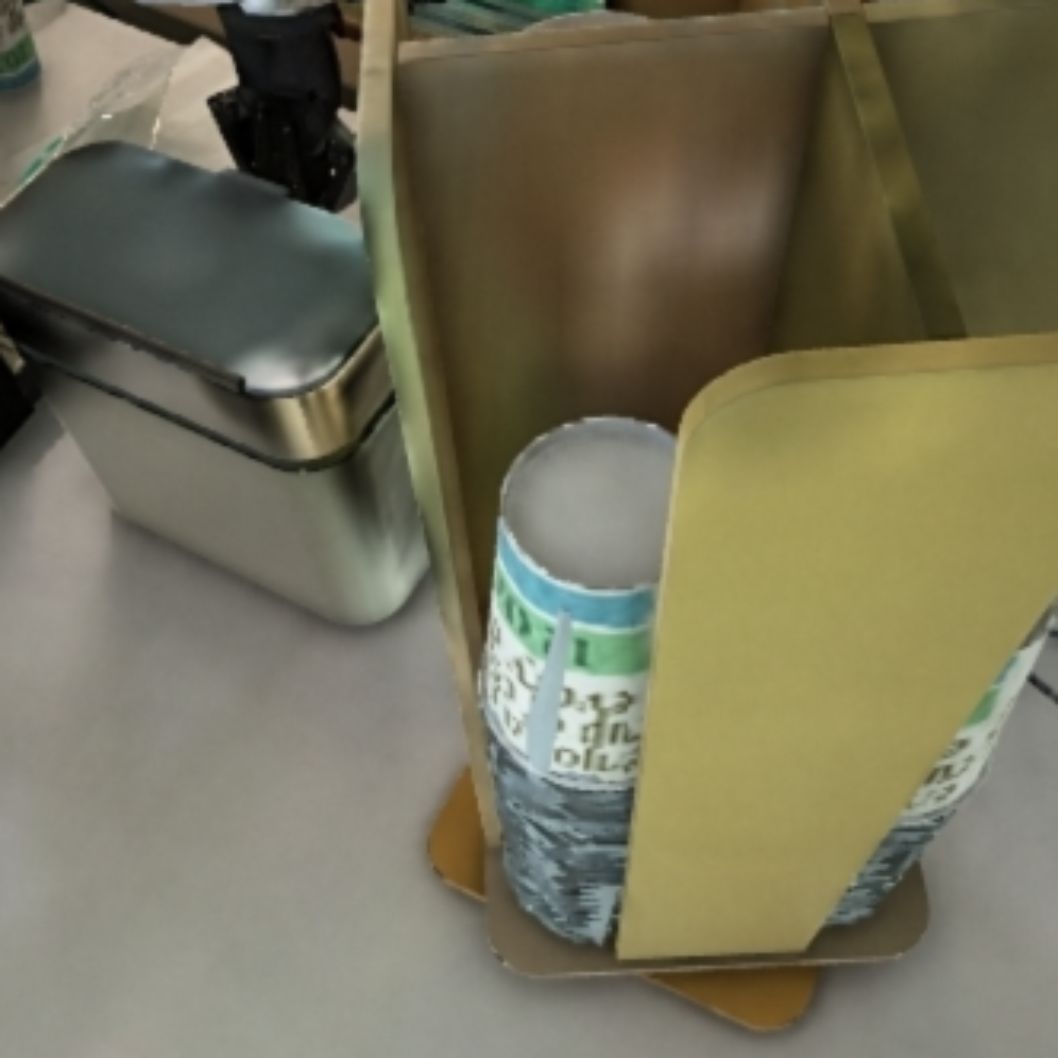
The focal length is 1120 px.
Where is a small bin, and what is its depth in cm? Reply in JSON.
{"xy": [167, 301], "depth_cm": 56.9}
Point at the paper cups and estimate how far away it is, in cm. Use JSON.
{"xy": [572, 830], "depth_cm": 42.7}
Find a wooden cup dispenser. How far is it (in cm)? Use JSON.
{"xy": [747, 237], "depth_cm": 30.3}
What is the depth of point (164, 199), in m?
0.610
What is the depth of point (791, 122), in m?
0.273
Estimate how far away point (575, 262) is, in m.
0.309
